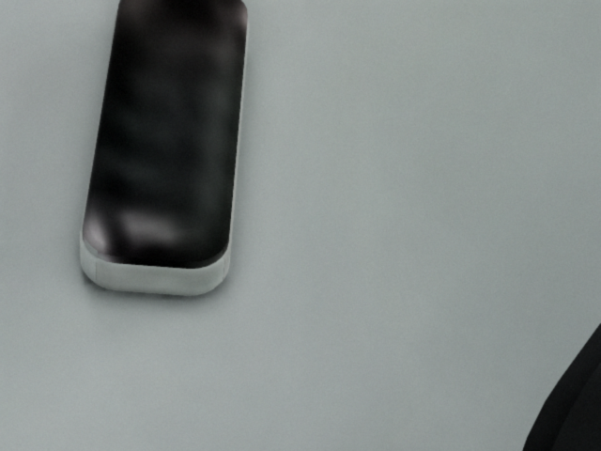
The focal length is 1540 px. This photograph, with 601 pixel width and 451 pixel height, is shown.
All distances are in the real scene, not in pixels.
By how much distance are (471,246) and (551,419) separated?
0.34 m

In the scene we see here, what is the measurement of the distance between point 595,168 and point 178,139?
15.2cm

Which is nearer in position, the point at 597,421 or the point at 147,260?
the point at 597,421

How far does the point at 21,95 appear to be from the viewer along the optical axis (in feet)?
1.80

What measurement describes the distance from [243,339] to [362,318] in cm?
4.0

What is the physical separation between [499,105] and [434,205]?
5.7 centimetres

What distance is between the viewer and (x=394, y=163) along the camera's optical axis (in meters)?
0.55

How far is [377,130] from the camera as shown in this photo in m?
0.56

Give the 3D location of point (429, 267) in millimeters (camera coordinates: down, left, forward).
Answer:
(14, -44, 518)

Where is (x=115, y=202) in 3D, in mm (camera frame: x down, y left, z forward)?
(-7, 60, 496)

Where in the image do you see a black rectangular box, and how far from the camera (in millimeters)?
(157, 157), 509 millimeters

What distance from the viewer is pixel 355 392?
1.588 feet

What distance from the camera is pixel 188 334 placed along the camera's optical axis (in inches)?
19.36

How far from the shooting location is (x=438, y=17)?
0.59 meters

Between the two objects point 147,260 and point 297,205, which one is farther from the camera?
point 297,205

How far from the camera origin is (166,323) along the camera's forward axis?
1.619 feet

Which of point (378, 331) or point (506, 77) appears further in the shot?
point (506, 77)

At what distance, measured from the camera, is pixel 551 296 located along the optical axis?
51.5 cm
